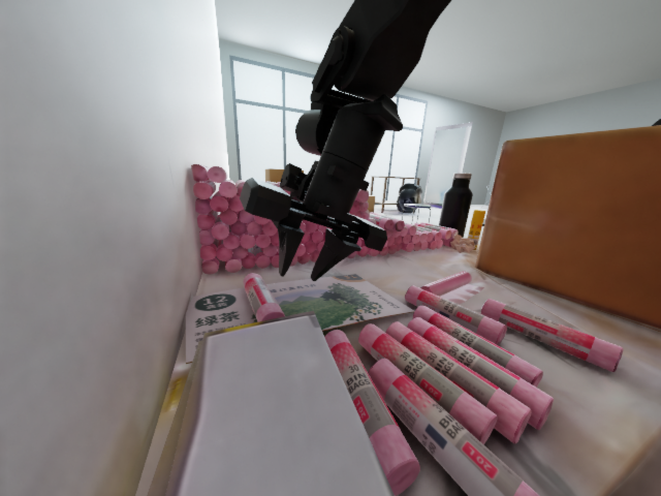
Distance between point (182, 457) and the black bottle near (451, 217) please
Give it in cm. A rough figure will do. Digits only.
76
What distance is the pink roll near (536, 331) from the camera at (cm)? A rough figure will do. Digits only.
27
What's the depth of the black bottle near (451, 217) in this frame (cm)? A rough figure will do. Digits only.
69
From the camera's viewpoint, is point (182, 457) closer in than point (123, 107)? Yes or no?
Yes
please estimate depth for point (36, 95)
Give it in cm. A rough figure will do. Digits only.
8
Depth-wise, how much farther is point (303, 270) than point (566, 471) (cm)? A rough figure will do. Digits only.
30
Depth comparison between point (511, 192) and point (74, 98): which is farther?
point (511, 192)
